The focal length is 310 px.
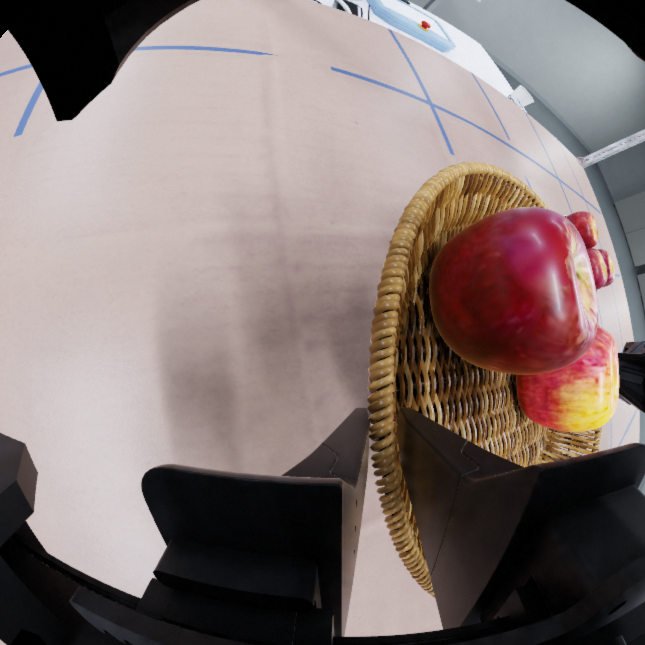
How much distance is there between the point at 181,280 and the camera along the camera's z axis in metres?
0.195

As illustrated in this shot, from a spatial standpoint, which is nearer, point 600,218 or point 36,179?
point 36,179

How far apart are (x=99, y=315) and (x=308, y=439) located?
165 mm

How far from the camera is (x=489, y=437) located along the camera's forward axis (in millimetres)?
160

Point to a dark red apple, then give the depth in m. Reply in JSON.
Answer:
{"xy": [510, 298], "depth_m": 0.095}

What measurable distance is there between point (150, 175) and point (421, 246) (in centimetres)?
20.1

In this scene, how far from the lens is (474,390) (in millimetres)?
160

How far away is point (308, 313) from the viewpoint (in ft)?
0.749

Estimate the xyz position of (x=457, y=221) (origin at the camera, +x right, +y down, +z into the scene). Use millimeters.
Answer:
(72, -55, 153)

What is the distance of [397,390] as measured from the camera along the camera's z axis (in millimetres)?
138

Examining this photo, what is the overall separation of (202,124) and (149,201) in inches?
3.49

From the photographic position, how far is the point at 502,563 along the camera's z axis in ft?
0.112

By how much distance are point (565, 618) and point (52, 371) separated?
0.239 metres

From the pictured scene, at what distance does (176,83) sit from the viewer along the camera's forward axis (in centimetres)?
21.6

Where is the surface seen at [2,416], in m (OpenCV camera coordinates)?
(-0.211, 0.055, 0.123)

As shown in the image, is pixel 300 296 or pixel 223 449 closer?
pixel 223 449

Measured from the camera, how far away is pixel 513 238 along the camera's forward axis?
9.4 centimetres

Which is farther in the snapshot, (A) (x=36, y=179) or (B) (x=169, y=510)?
(A) (x=36, y=179)
